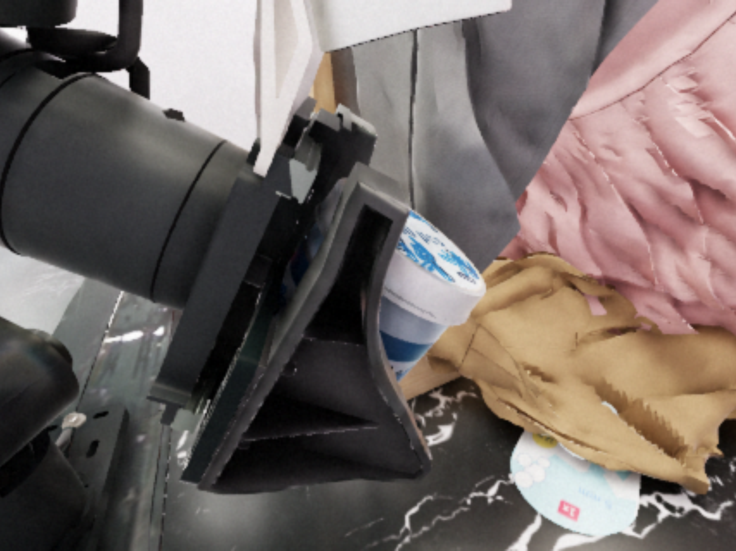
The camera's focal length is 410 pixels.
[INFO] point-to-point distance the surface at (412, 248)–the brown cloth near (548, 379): 23 cm.
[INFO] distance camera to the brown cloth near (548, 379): 30 cm.
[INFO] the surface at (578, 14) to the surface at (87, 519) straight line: 36 cm.
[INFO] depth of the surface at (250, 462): 13 cm.
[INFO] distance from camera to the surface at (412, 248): 13 cm.
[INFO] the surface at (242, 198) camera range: 10 cm.
